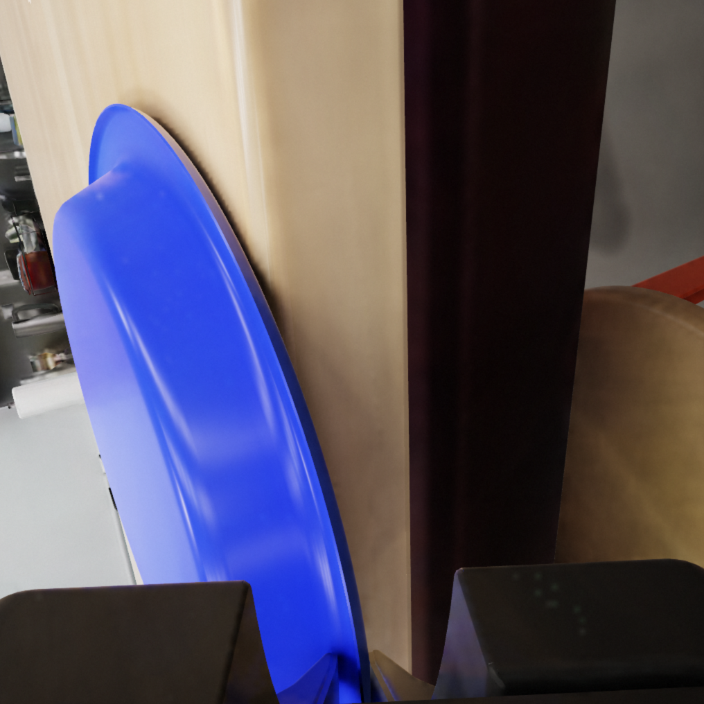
[request] Give me the range from the camera to the surface at (574, 282). Round it.
[reply] 8 inches
[request] Give me the range from the camera to the surface at (675, 251). Round it.
[reply] 47 inches
[request] Give me the range from the camera to the surface at (698, 358). Round it.
[reply] 16 inches
[request] Give me the range from the camera to the surface at (582, 246). Round it.
[reply] 8 inches
